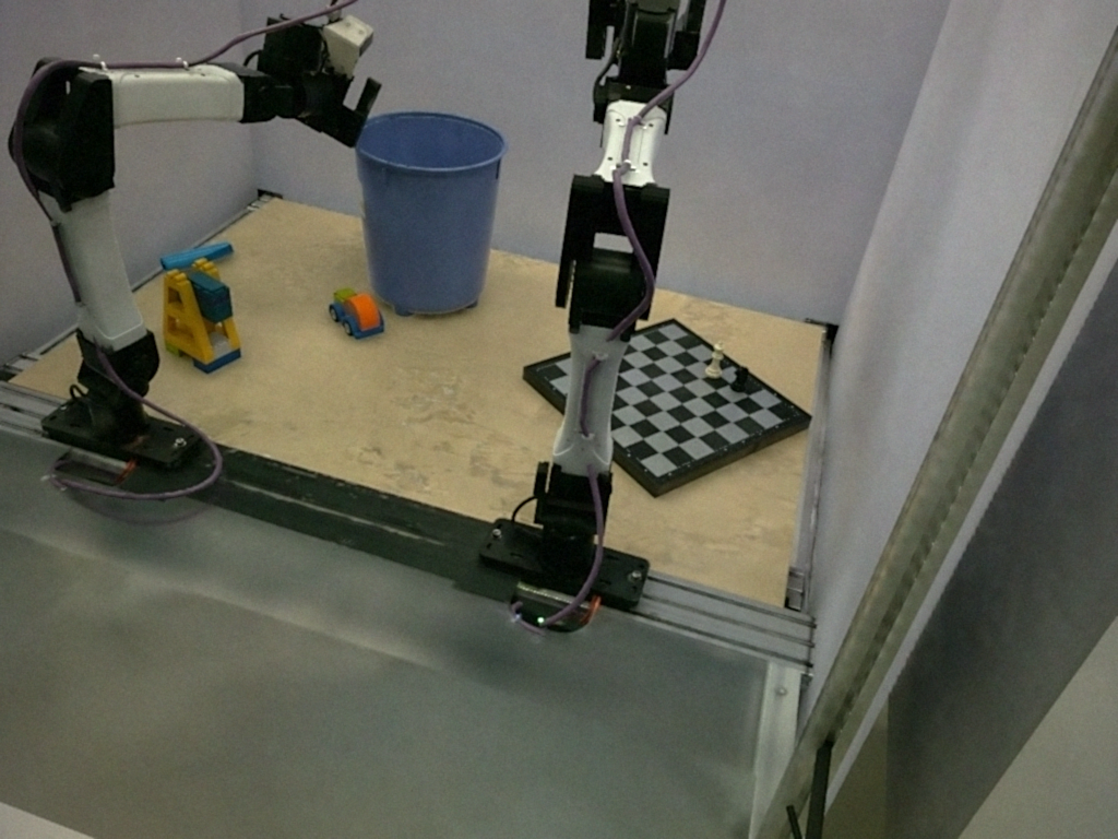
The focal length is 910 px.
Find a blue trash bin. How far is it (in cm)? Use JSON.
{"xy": [454, 182], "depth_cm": 136.3}
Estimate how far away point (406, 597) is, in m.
1.04
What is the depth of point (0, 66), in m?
1.22
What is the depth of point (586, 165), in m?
1.64
